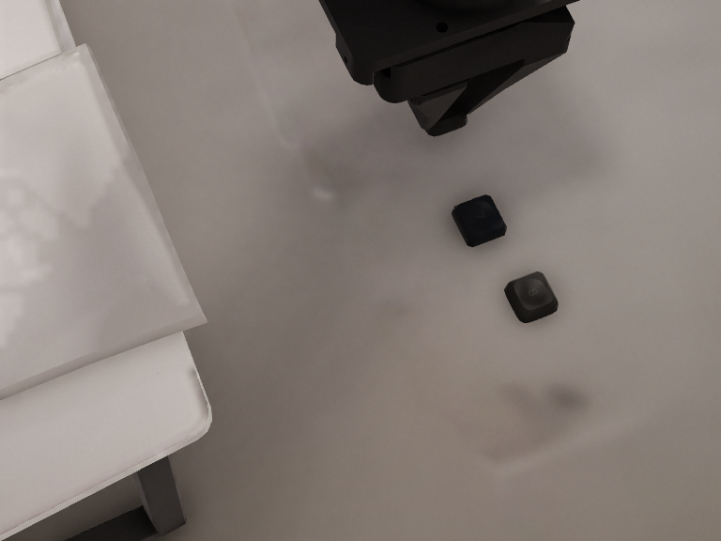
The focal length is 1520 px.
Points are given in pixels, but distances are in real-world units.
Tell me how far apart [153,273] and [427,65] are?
0.414 ft

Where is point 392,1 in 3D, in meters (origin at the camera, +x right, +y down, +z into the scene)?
(0.011, -0.087, 0.493)

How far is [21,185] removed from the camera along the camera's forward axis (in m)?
0.444

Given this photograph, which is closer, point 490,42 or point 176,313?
point 176,313

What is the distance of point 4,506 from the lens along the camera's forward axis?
413 millimetres

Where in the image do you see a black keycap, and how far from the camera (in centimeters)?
[523,300], 59.4 centimeters

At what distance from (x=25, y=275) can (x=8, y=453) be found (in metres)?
0.051

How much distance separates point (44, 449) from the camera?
41.8 cm

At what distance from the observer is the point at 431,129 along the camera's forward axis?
0.589m

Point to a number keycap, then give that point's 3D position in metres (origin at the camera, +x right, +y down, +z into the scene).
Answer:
[474, 229], at (0.046, -0.016, 0.607)

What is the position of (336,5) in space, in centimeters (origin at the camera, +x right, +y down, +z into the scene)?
(-0.8, -8.6, 49.1)

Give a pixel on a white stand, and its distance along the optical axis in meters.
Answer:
[52, 446], 0.417 meters

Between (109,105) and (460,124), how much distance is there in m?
0.182

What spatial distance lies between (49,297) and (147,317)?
3.0 cm

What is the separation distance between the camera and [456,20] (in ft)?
1.607

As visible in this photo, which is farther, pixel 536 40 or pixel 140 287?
pixel 536 40

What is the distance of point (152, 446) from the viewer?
41.3 centimetres

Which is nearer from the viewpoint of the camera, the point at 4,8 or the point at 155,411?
the point at 155,411

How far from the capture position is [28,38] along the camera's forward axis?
1.519 ft

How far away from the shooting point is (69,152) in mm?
446
